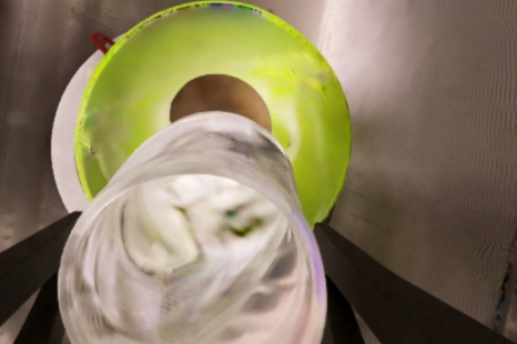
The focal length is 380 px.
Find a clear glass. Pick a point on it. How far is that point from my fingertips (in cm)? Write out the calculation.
Where the fingertips would meet: pixel (198, 233), depth ≈ 11.6 cm
Clear glass: pixel (229, 220), depth ≈ 20.4 cm
Forward = object depth - fingertip depth = 20.4 - 11.6 = 8.8 cm
Right of the fingertips ≈ 1.4 cm
Down from the fingertips ≈ 1.8 cm
Distance = √(forward² + right² + down²) = √(8.8² + 1.4² + 1.8²) = 9.1 cm
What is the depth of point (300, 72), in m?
0.243
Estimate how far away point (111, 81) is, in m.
0.233
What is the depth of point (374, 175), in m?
0.272
